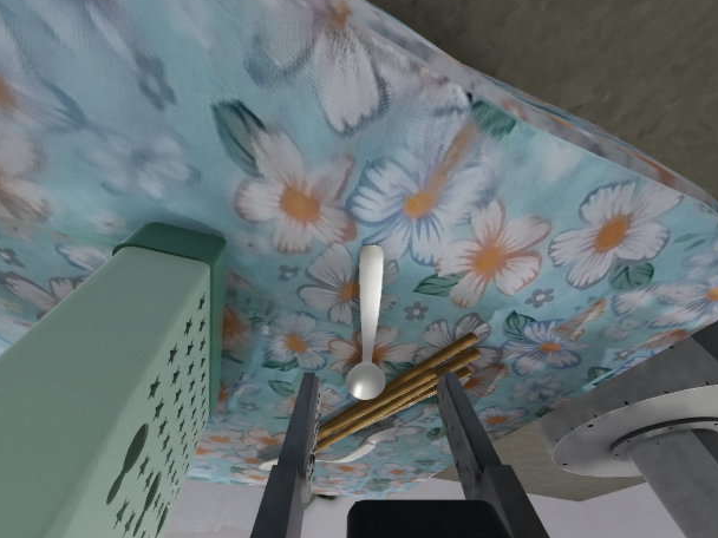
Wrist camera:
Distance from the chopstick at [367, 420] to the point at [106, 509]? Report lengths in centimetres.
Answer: 22.3
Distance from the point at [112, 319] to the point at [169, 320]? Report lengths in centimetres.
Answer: 1.9
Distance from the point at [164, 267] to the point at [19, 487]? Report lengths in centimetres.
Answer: 8.9
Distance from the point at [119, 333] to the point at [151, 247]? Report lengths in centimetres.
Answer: 5.2
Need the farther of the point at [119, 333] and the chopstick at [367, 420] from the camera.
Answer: chopstick at [367, 420]
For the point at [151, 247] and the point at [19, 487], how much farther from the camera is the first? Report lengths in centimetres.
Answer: 7.3
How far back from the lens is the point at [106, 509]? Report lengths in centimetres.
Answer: 10.2
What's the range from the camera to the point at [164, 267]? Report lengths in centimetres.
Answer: 14.2
